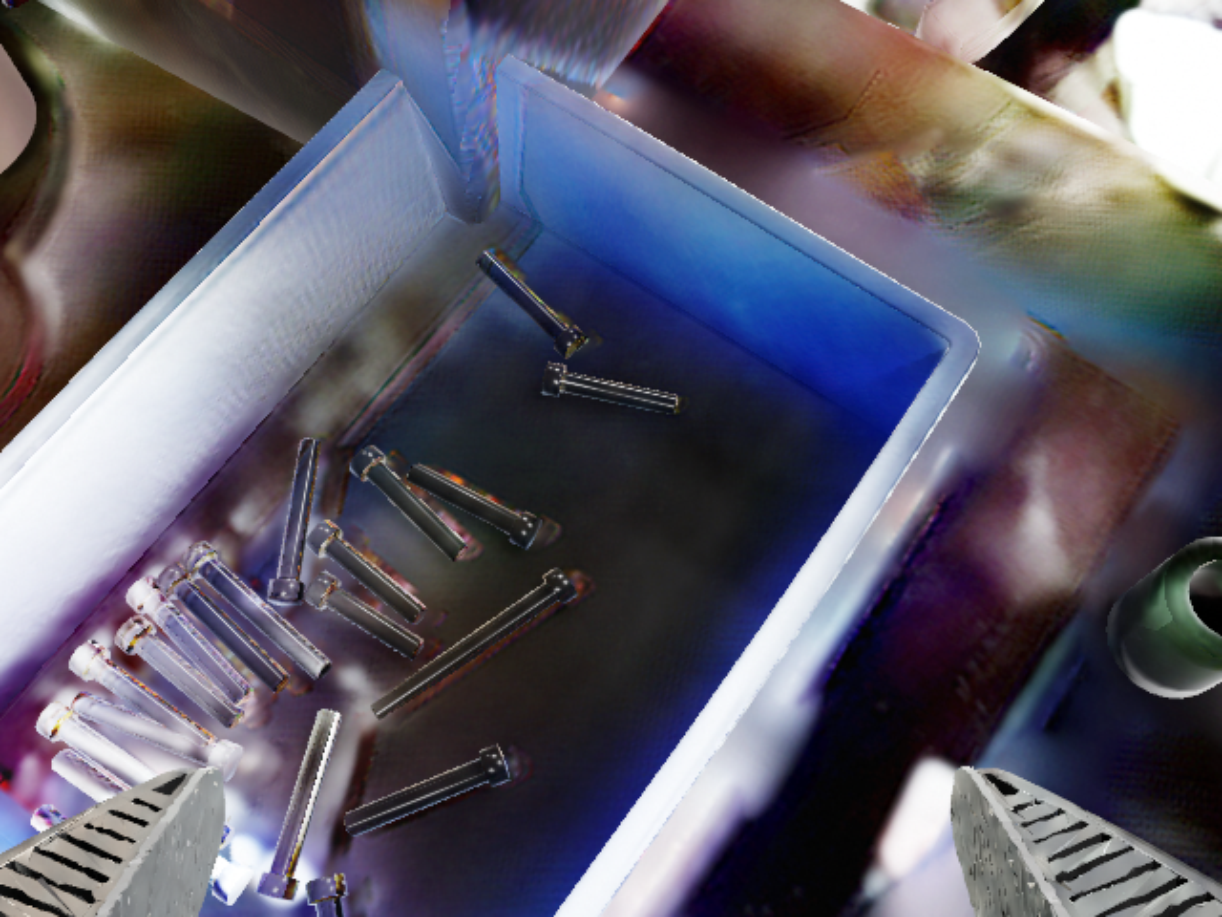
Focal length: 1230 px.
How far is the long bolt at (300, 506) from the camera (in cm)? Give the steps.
Actual span ≈ 5.7 cm
Endpoints: (284, 605), (312, 437)
Span in pixels = √((312 - 284)² + (605 - 437)²) = 170 px
Distance = focal length × actual span / span in pixels = 1230 × 5.7 / 170 = 41.2 cm
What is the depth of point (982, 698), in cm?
38.7
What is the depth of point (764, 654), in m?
0.314
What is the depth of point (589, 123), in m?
0.378
